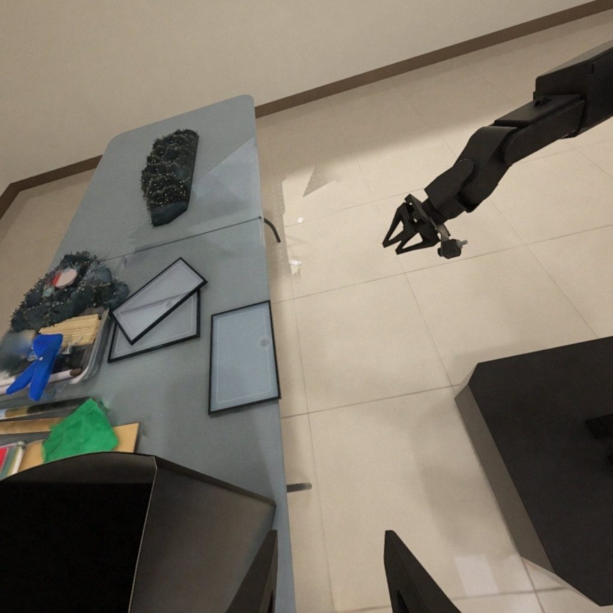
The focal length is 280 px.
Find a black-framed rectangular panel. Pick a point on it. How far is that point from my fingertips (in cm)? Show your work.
Where the fingertips would meet: pixel (330, 544), depth ≈ 10.1 cm
Black-framed rectangular panel: pixel (247, 375), depth ≈ 58.5 cm
Forward = object depth - fingertip depth = 58.5 - 10.1 = 48.4 cm
Right of the fingertips ≈ -13.1 cm
Down from the fingertips ≈ 5.7 cm
Total distance = sqrt(forward^2 + right^2 + down^2) = sqrt(48.4^2 + (-13.1)^2 + 5.7^2) = 50.5 cm
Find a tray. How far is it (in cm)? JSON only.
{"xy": [91, 361], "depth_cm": 65.1}
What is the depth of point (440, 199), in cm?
48.0
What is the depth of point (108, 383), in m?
0.656
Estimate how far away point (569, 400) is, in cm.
87.3
